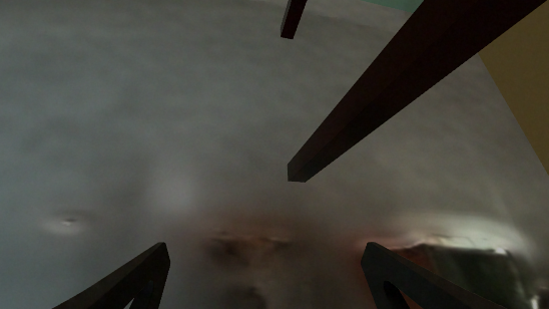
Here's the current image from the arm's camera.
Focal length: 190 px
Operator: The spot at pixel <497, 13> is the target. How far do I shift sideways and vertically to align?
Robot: 168 millimetres to the right / 114 millimetres up
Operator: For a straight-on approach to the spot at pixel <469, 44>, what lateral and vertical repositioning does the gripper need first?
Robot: 171 millimetres to the right / 98 millimetres up
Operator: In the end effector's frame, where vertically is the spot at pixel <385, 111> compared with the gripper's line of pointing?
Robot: 38 millimetres up
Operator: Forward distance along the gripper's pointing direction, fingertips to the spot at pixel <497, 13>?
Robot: 109 millimetres
